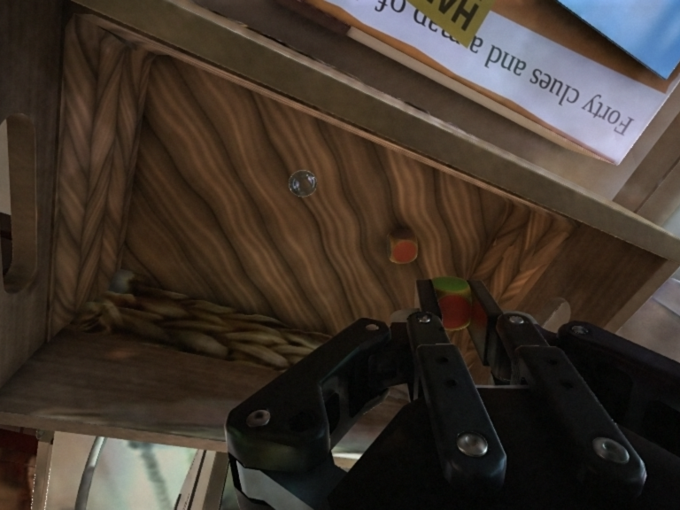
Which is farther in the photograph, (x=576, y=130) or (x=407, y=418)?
(x=576, y=130)

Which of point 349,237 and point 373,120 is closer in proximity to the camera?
point 373,120

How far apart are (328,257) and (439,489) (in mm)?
208

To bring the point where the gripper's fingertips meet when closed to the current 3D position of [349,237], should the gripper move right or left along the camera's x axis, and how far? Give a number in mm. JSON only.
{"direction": "left", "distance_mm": 43}

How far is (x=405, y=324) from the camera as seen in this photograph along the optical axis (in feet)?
0.419

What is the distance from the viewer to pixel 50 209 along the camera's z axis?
16.7cm

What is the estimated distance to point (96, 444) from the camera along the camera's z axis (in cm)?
49.7

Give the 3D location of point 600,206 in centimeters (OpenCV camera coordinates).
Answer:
(9.9, -1.8, 12.5)

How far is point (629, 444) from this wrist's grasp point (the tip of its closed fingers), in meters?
0.102

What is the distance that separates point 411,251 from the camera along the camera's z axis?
24.6cm

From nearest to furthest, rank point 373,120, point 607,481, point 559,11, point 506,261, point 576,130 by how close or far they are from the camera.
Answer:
point 607,481 < point 373,120 < point 559,11 < point 576,130 < point 506,261

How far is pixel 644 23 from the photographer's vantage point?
0.510ft

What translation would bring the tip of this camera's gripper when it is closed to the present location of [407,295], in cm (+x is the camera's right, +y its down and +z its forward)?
(0.6, 1.2, 12.3)

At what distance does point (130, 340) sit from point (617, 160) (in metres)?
0.310

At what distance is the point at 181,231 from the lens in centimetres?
25.1

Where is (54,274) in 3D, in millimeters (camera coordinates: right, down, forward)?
(-138, 10, 185)

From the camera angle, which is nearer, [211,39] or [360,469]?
[360,469]

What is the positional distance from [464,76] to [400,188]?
0.281ft

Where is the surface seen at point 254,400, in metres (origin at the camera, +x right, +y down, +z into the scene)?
(-0.020, 0.035, 0.087)

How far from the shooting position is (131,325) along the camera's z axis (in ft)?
0.751

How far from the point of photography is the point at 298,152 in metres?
0.230

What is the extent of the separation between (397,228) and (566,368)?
0.595 feet

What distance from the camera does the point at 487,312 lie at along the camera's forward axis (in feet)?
0.417

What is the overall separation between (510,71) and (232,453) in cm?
20.2

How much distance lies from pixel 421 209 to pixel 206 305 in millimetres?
173

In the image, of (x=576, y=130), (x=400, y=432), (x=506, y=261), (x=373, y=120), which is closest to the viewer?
(x=400, y=432)

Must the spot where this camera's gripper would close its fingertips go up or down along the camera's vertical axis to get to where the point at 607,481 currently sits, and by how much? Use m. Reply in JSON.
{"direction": "down", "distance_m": 0.019}
